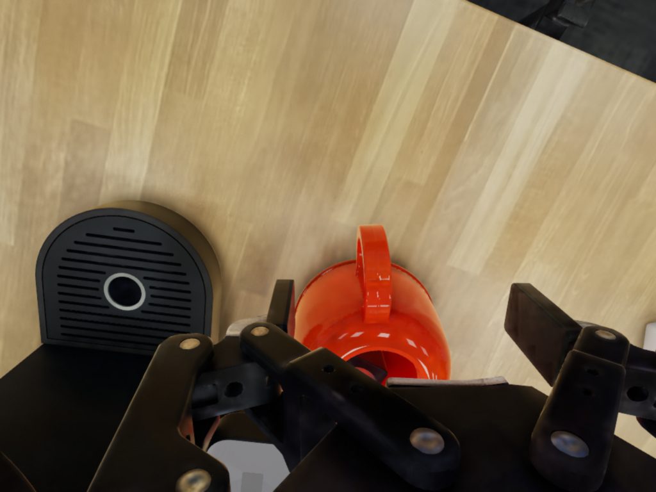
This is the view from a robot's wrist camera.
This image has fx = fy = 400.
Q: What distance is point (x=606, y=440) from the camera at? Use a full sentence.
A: Point (x=606, y=440) sits 7.2 centimetres from the camera.
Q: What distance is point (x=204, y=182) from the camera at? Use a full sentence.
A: Point (x=204, y=182) sits 28.0 centimetres from the camera.
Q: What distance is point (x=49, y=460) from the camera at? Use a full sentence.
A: Point (x=49, y=460) sits 20.0 centimetres from the camera.
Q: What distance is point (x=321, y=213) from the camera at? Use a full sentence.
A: Point (x=321, y=213) sits 28.7 centimetres from the camera.
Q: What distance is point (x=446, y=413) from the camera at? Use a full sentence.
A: Point (x=446, y=413) sits 8.8 centimetres from the camera.
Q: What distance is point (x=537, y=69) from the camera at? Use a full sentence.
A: Point (x=537, y=69) sits 25.9 centimetres from the camera.
